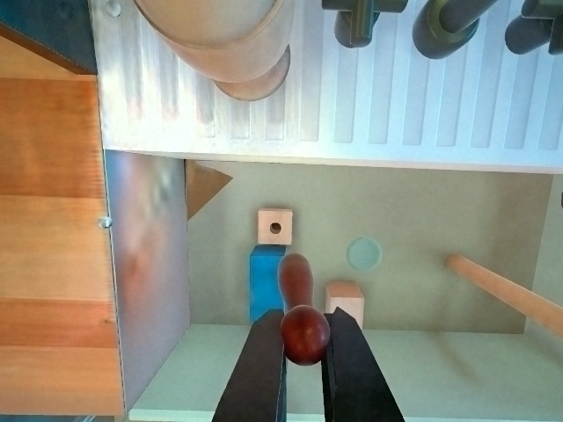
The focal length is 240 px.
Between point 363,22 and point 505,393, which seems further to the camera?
point 505,393

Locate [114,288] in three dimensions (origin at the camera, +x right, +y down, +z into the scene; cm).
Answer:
(-9.5, 4.5, 14.8)

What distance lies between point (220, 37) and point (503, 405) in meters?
0.262

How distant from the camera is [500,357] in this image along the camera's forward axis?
0.200 metres

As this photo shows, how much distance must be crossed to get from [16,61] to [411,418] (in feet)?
0.984

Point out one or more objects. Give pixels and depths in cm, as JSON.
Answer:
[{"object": "wooden square block", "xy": [266, 237], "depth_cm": 21.6}, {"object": "dark red wooden handle", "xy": [296, 327], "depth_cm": 7.5}, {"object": "wooden stick", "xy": [521, 296], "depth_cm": 14.6}]

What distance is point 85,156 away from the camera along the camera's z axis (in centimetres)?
13.7

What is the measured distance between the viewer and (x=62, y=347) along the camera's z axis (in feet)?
0.512

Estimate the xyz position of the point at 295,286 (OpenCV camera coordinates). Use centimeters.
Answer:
(0.6, 3.2, 10.4)

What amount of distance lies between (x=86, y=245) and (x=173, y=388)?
0.115 m

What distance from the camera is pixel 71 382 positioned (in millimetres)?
159

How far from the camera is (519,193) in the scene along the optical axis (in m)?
0.210

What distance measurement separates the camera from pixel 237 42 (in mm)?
70

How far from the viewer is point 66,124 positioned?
13.5cm

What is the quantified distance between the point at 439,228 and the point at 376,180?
0.249 feet

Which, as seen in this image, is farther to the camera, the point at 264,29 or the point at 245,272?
the point at 245,272

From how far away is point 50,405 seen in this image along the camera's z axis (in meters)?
0.163

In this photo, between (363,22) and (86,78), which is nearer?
(363,22)
